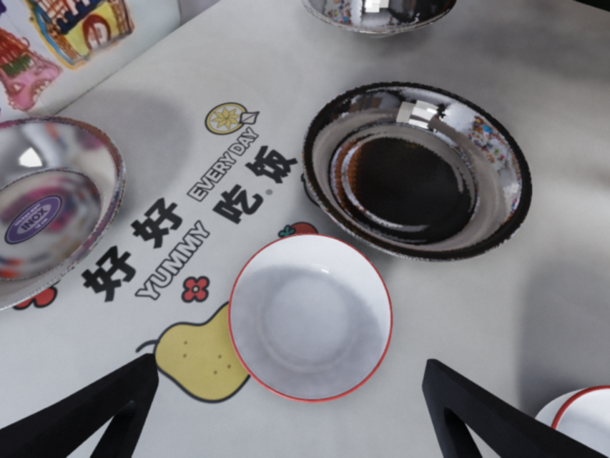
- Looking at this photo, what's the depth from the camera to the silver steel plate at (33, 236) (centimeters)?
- 19.2 centimeters.
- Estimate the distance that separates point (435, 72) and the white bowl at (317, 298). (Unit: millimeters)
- 262 millimeters.
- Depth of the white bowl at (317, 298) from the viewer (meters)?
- 0.179 meters.
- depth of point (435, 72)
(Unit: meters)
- 0.291 meters.
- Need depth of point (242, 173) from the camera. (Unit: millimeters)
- 226 millimeters.
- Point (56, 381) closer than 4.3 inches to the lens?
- No.
